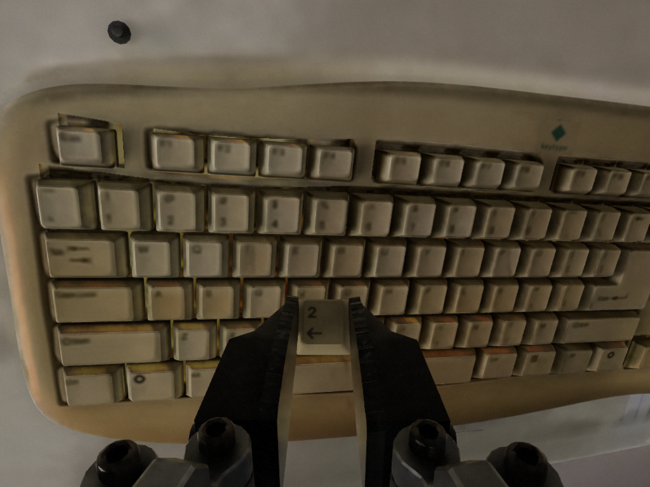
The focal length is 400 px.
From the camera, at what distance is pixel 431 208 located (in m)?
0.165

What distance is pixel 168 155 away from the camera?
0.138m

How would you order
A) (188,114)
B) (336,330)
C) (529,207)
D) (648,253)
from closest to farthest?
(336,330) < (188,114) < (529,207) < (648,253)

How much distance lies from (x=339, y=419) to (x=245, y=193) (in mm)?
128

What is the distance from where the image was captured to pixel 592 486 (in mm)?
1195

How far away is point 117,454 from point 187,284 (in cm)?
10.5

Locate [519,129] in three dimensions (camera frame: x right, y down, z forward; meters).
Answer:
(0.082, -0.048, 0.169)

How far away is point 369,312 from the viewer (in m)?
0.113

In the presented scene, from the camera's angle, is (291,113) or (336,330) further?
(291,113)

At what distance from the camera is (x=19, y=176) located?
136 mm

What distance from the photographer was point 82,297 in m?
0.149

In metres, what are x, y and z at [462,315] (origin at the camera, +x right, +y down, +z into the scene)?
(0.067, 0.035, 0.196)

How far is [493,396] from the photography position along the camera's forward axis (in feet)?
0.722

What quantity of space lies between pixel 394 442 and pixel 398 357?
0.082ft

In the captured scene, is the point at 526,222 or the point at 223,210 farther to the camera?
the point at 526,222

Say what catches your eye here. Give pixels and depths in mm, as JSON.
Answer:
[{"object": "round black screw", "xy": [122, 30], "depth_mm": 141}]

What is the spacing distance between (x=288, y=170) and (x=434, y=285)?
0.276 feet

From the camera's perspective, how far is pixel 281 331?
0.091 m
